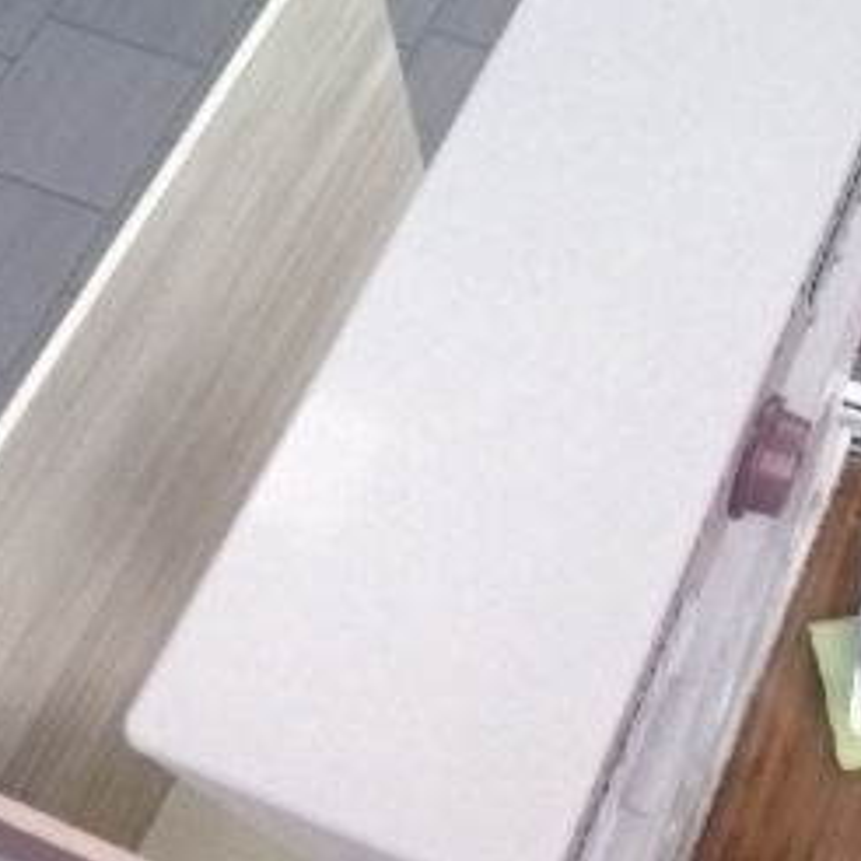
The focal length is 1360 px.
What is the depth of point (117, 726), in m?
0.908
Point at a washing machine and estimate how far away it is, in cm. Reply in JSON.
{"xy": [621, 264], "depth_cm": 47.8}
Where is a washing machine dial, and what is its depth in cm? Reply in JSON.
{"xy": [757, 477], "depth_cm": 48.9}
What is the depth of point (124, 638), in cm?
87.4
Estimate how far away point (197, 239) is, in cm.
78.5
